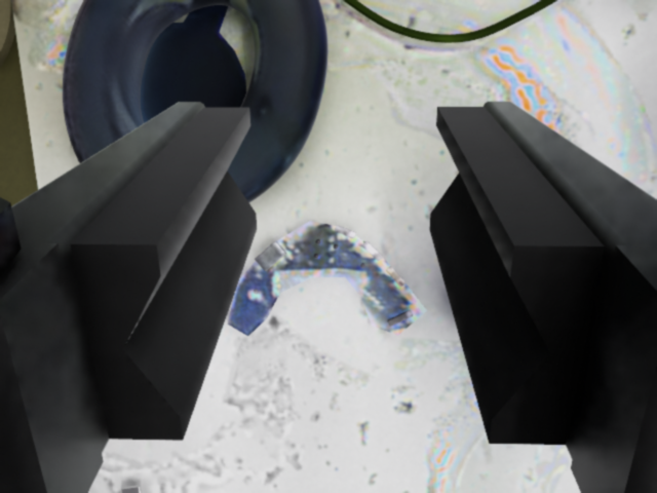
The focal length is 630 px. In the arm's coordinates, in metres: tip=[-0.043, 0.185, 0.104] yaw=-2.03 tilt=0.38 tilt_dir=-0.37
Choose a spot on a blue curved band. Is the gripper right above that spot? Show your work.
Blue curved band: pixel (253, 296)
Where the gripper would land: (358, 192)
Gap right in the image ≈ -0.035 m
Gap up in the image ≈ -0.037 m
Image right, in the arm's axes = (cos(yaw), sin(yaw)) = (cos(-2.03), sin(-2.03)) = (-0.443, -0.896)
Image up, in the arm's axes = (-sin(yaw), cos(yaw)) = (0.896, -0.443)
Move = gap right × image right + gap up × image up = -0.035 × (-0.443, -0.896) + (-0.037) × (0.896, -0.443) = (-0.018, 0.048) m
Goal = tip + move = (-0.043, 0.185) + (-0.018, 0.048) = (-0.061, 0.233) m
Length of the move = √((-0.018)² + 0.048²) = 0.051 m
Lined up (within 0.02 m)? 0.051 ≥ 0.02, so no
